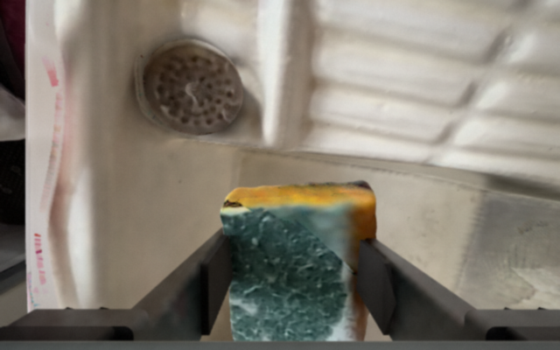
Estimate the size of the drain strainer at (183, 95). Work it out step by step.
Real span ≈ 6.2 cm
Edges: (160, 119), (224, 55)
Apparent span = √((224 - 160)² + (119 - 55)²) = 91 px
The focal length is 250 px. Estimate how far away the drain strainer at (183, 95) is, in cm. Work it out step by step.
Distance = focal length · real span / apparent span = 250 · 6.2 / 91 = 17.0 cm
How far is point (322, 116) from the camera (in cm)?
20.4
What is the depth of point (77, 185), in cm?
14.1
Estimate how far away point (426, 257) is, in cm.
43.7
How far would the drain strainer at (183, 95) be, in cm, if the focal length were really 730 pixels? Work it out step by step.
Distance = focal length · real span / apparent span = 730 · 6.2 / 91 = 49.7 cm
